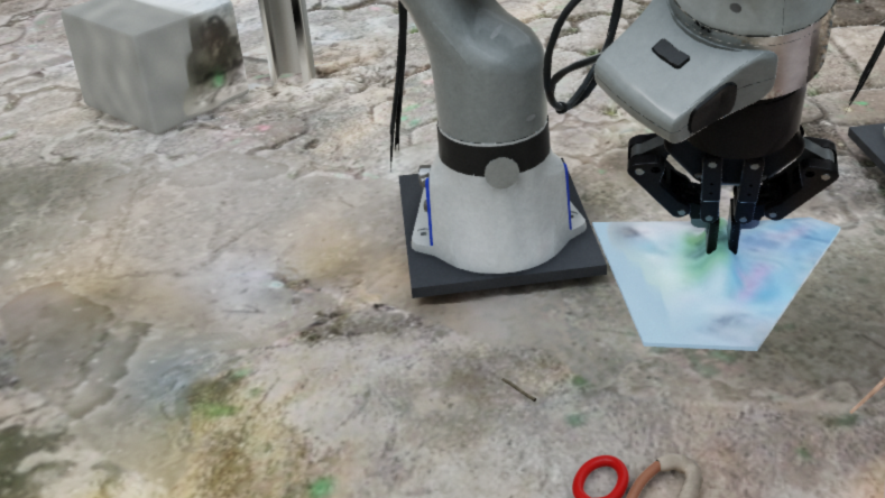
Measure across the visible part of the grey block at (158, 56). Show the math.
True size: about 24.4 cm
Endpoints: (77, 78), (238, 35)
Apparent size = sqrt((238 - 77)^2 + (78 - 35)^2) = 167 px
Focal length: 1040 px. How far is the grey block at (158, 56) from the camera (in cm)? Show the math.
Depth = focal length * true size / apparent size = 1040 * 24.4 / 167 = 152.0 cm
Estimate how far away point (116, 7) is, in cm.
145.1
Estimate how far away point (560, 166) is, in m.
1.066
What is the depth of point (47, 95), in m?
1.564
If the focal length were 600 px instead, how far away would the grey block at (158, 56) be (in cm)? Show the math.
Depth = focal length * true size / apparent size = 600 * 24.4 / 167 = 87.7 cm
